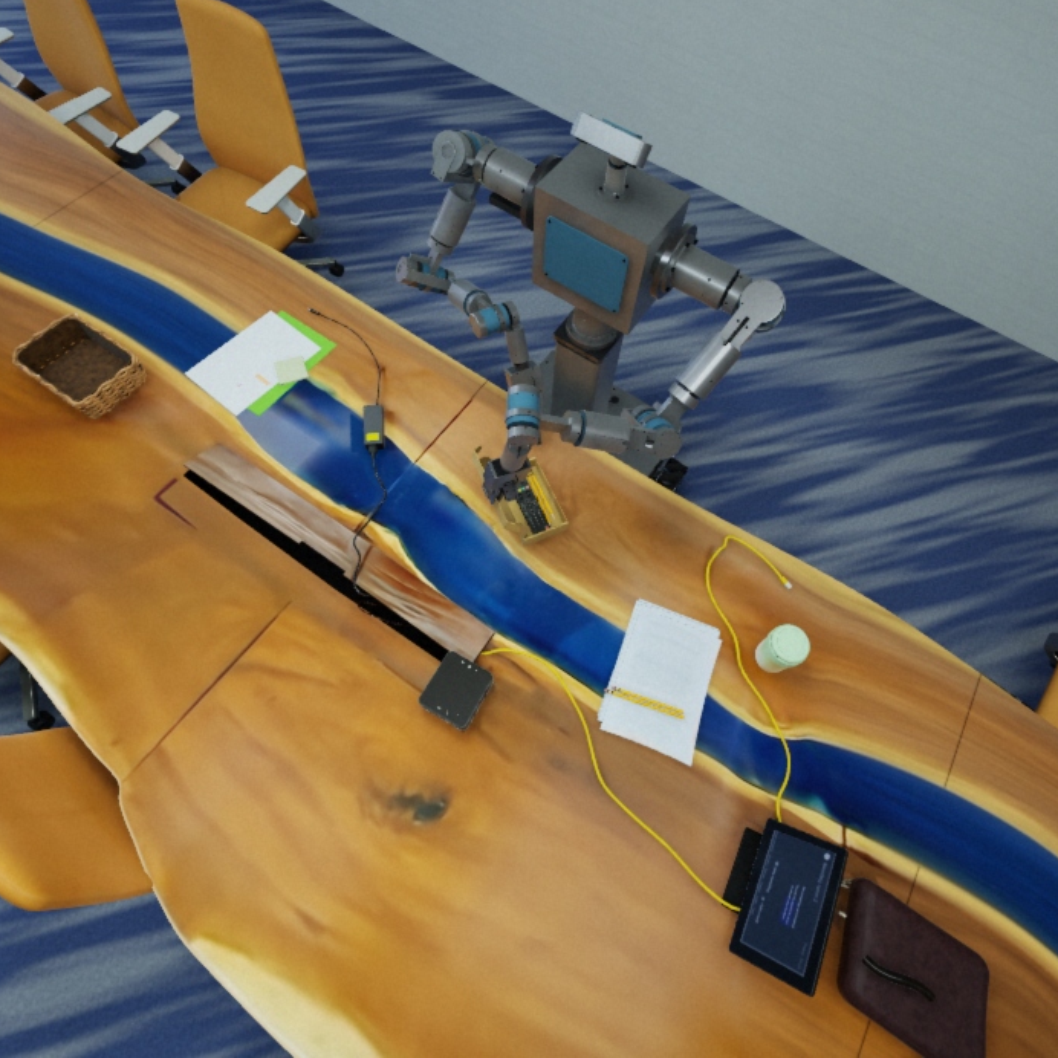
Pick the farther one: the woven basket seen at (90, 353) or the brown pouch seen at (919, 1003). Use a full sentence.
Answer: Of the woven basket seen at (90, 353) and the brown pouch seen at (919, 1003), the more remote from the camera is the woven basket.
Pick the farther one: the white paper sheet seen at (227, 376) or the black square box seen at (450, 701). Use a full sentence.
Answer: Of the white paper sheet seen at (227, 376) and the black square box seen at (450, 701), the more remote from the camera is the white paper sheet.
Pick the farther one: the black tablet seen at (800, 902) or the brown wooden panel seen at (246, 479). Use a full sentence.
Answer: Of the black tablet seen at (800, 902) and the brown wooden panel seen at (246, 479), the more remote from the camera is the brown wooden panel.
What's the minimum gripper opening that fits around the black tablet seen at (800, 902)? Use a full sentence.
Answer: In reality, the black tablet seen at (800, 902) is 0.23 meters wide.
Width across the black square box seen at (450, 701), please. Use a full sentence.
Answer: The real width of the black square box seen at (450, 701) is roughly 0.12 meters.
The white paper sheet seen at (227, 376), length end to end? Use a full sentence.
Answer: Taking its longest dimension, the white paper sheet seen at (227, 376) measures about 0.29 meters.
